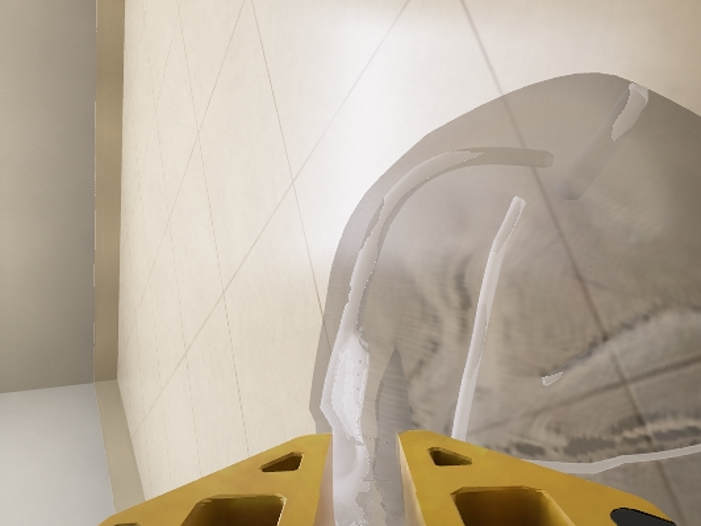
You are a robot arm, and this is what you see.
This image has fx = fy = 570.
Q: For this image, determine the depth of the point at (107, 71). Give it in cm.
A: 171.1 centimetres
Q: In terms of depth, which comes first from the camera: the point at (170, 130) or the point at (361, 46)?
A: the point at (361, 46)
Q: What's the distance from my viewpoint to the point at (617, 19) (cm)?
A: 26.5 centimetres
